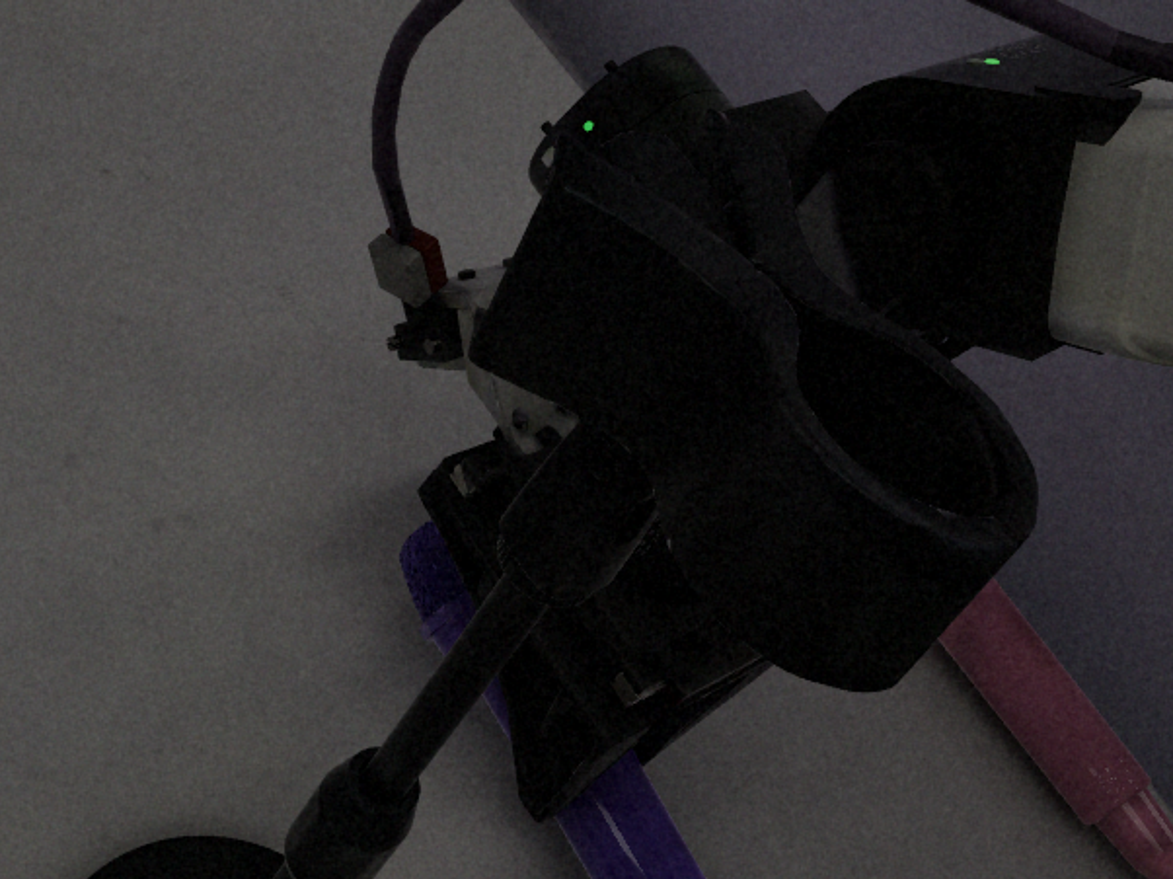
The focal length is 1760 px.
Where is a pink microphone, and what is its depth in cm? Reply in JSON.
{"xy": [1133, 823], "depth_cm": 69.6}
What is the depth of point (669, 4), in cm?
89.8
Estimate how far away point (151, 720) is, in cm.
57.9
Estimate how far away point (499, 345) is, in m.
0.30
